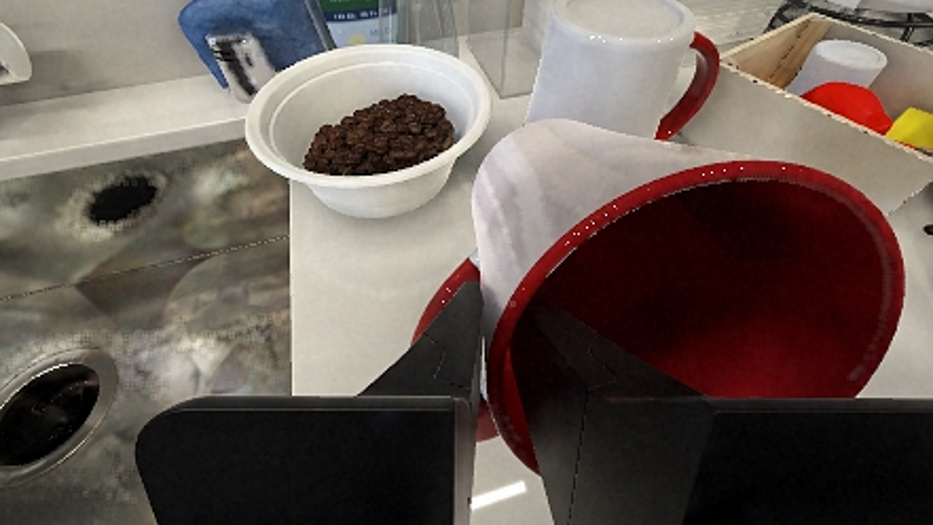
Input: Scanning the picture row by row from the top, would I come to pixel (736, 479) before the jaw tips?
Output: no
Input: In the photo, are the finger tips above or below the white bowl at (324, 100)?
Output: below
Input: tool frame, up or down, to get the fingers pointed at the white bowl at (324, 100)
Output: up
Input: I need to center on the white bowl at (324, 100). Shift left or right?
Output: left
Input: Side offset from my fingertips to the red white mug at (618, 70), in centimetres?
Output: 7 cm to the right
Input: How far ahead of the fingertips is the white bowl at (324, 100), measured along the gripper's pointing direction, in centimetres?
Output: 21 cm
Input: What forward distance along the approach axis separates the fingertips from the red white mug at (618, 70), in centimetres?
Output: 11 cm
